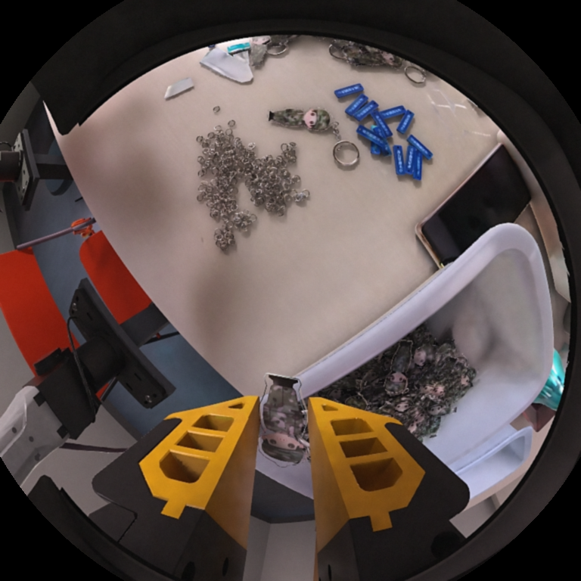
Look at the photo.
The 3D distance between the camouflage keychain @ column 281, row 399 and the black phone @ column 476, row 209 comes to 243 mm.
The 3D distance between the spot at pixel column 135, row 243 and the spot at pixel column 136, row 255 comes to 15 mm.
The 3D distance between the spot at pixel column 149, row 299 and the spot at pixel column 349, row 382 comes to 568 mm.
